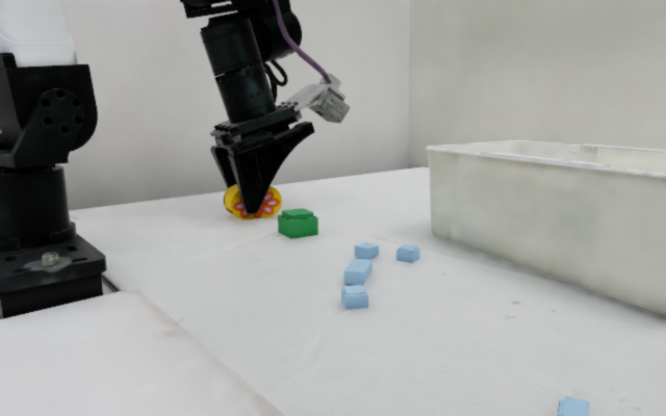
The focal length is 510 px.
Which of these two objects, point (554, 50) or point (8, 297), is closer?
point (8, 297)

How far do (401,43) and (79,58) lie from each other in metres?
0.656

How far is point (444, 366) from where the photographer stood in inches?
10.80

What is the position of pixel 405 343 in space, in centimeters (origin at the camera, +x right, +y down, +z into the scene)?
(4.2, 8.0, 30.0)

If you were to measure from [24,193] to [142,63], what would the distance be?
1.369 ft

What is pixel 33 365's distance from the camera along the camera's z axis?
0.904ft

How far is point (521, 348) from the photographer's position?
0.293 metres

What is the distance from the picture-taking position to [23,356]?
0.937 ft

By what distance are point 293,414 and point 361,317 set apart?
11.1 cm

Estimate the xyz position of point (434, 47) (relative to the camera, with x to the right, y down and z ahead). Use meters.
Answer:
(0.212, -0.336, 1.066)

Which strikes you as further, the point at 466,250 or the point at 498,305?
the point at 466,250

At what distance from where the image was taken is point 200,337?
12.14 inches

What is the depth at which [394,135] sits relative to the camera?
44.46 inches

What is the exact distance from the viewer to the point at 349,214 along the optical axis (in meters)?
0.632

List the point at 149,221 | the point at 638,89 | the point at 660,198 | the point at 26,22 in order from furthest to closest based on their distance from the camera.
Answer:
the point at 638,89
the point at 149,221
the point at 26,22
the point at 660,198

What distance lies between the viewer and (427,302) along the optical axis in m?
0.361

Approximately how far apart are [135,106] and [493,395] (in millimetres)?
671

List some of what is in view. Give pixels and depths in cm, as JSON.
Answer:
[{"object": "white container", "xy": [492, 206], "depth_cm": 45.1}, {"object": "small light blue toy brick", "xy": [354, 301], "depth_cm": 34.8}, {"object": "green toy brick", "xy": [309, 226], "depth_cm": 53.0}]
